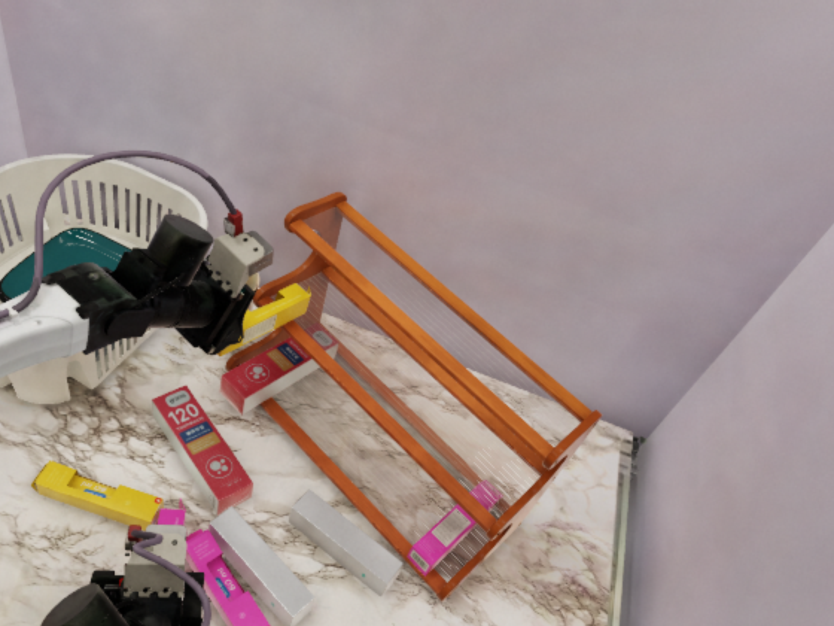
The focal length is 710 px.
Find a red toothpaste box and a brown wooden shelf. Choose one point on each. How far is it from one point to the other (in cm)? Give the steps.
Red toothpaste box: pixel (228, 491), depth: about 98.0 cm
Brown wooden shelf: pixel (393, 398), depth: about 100.9 cm
Offset across the image: about 25.8 cm
Depth offset = 100.9 - 98.0 = 2.9 cm
Total distance = sqrt(offset across the image^2 + depth offset^2) = sqrt(25.8^2 + 2.9^2) = 26.0 cm
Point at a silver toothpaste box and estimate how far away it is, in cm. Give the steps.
Position in the image: (271, 573)
Edges: (214, 517), (305, 616)
Span in the image = sqrt((305 - 214)^2 + (616 - 517)^2) = 134 px
True span: about 17.5 cm
Depth = focal length * true span / span in the image = 710 * 17.5 / 134 = 92.7 cm
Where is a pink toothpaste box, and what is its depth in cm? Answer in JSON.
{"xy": [250, 617], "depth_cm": 88.4}
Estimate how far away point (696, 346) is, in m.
1.13
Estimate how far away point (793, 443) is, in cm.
83.8
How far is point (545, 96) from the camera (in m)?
0.92
